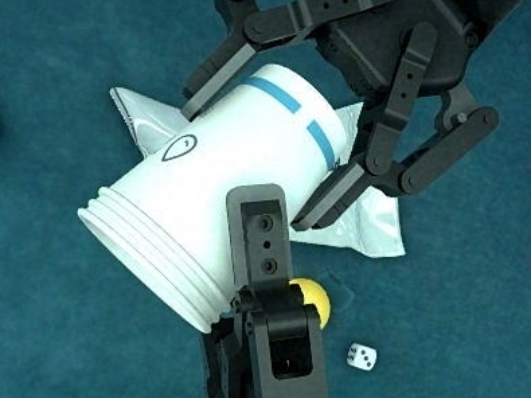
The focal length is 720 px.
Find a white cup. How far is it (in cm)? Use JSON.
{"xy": [249, 137], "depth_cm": 28.4}
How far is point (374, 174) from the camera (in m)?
0.318
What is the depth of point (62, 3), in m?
0.504
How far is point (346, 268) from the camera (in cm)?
57.4
